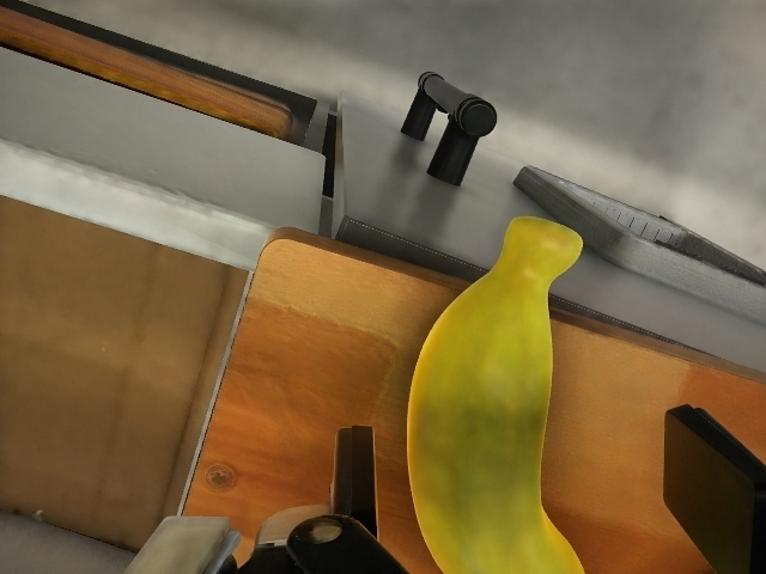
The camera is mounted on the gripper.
- How far should the hand move laterally to line up with the spot at pixel [631, 520] (m)? Reply in plain English.
- Maybe 0.037 m to the right.
- For alignment with the spot at pixel [16, 539], what lateral step should the arm take (m)? Reply in plain English.
- It's 0.158 m to the left.
- vertical offset, wrist-cam image, gripper line to the spot at pixel [16, 539]
In m, please. Reply in plain English.
- 0.090 m down in the tool frame.
